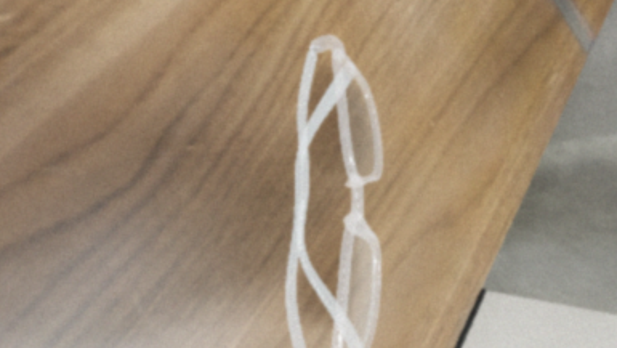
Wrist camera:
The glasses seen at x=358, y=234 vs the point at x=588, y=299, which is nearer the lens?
the glasses seen at x=358, y=234
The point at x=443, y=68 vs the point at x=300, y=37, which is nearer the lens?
the point at x=300, y=37
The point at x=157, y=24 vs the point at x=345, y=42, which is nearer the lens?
the point at x=157, y=24
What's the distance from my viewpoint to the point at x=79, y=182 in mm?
145 mm
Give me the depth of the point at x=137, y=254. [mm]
151 mm
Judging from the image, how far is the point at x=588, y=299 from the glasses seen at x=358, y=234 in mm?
1145 mm
